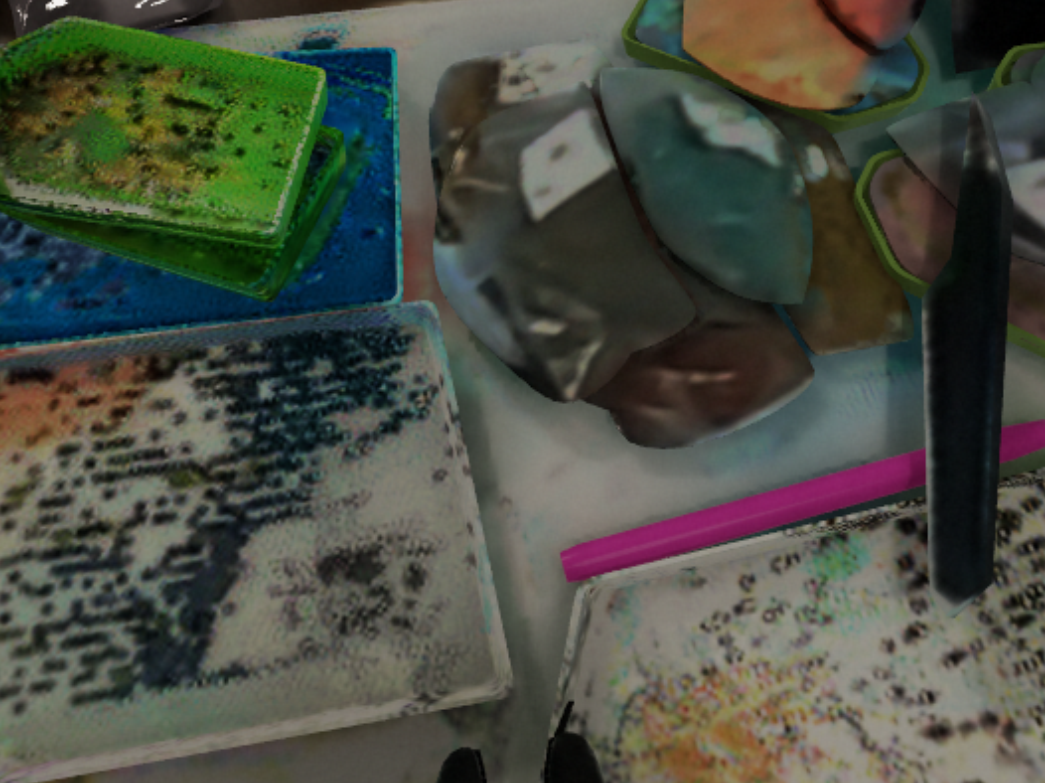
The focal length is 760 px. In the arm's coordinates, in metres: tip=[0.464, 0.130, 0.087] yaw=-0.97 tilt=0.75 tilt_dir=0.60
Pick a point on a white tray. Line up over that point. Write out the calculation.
White tray: at (70, 477)
Spot straight below the gripper: (528, 714)
Gap right in the picture ≈ -0.096 m
Gap up in the picture ≈ 0.046 m
Picture right, in the arm's axes = (cos(yaw), sin(yaw)) = (cos(-0.97), sin(-0.97)) = (0.565, -0.825)
Picture up, in the arm's axes = (-sin(yaw), cos(yaw)) = (0.825, 0.565)
Move = gap right × picture right + gap up × picture up = -0.096 × (0.565, -0.825) + 0.046 × (0.825, 0.565) = (-0.016, 0.105) m
Target = tip + move = (0.464, 0.130) + (-0.016, 0.105) = (0.448, 0.235) m
Length of the move = √((-0.016)² + 0.105²) = 0.106 m
Lined up already (within 0.02 m)? 0.106 ≥ 0.02, so no
